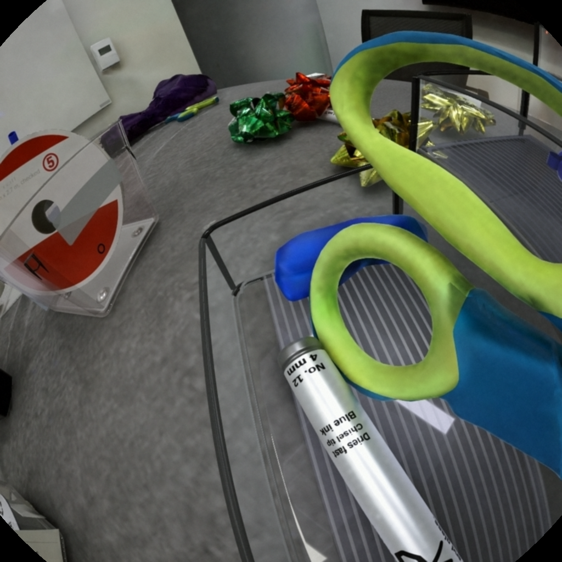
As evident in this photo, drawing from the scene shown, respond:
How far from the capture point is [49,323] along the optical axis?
13.3cm

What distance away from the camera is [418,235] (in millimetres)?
77

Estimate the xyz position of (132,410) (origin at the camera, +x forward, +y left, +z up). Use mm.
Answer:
(84, 63, -55)

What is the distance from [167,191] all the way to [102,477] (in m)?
0.201

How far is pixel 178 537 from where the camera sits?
49mm

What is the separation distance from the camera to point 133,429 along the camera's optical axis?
0.078 m

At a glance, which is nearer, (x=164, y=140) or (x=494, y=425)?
(x=494, y=425)

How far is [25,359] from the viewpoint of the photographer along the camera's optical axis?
0.119 m

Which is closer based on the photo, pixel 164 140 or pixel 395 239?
pixel 395 239

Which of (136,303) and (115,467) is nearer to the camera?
(115,467)

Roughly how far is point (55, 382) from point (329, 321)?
163 mm

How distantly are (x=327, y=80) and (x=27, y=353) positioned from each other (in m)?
0.402

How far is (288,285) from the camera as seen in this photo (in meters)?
0.080

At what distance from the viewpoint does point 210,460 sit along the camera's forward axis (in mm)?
67

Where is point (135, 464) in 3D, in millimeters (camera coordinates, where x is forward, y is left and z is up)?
(68, 57, -71)

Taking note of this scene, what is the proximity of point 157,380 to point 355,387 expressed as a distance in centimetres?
7.7

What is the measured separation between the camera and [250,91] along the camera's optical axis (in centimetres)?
39.0
